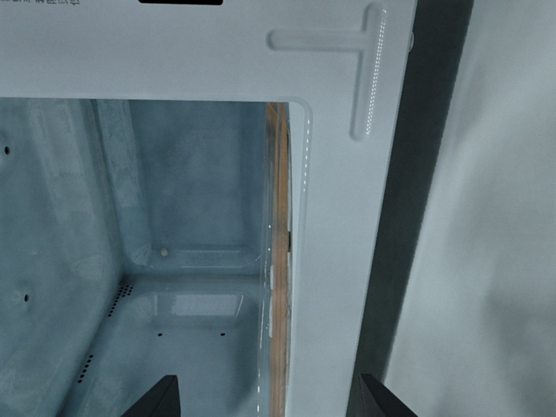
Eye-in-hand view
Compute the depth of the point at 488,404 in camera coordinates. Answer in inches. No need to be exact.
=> approx. 5 in
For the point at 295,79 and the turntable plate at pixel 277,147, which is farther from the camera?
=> the turntable plate at pixel 277,147
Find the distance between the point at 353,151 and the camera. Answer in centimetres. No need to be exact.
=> approx. 13 cm
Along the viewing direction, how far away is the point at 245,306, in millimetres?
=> approx. 456 mm
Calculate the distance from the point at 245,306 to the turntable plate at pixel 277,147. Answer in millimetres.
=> approx. 325 mm
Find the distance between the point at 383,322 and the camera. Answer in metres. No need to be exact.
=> approx. 0.21 m
